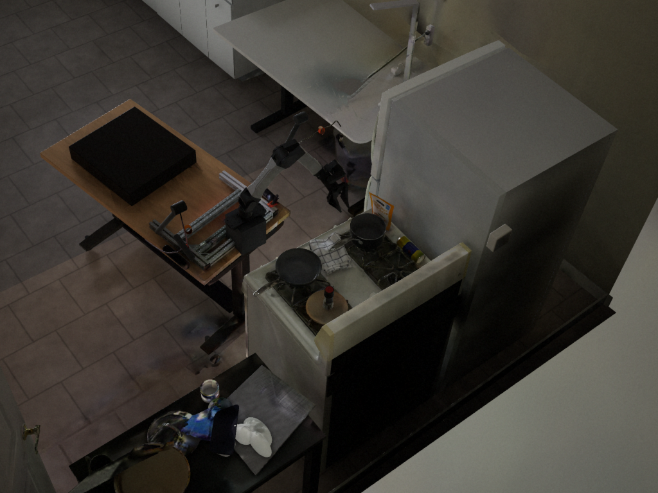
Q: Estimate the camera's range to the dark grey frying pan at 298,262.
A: Close to 3.92m.
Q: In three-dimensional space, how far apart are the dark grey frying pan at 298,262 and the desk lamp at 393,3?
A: Roughly 1.55m.
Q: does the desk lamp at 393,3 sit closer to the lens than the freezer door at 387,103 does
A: Nope
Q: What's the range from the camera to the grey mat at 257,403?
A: It's 3.67m away.
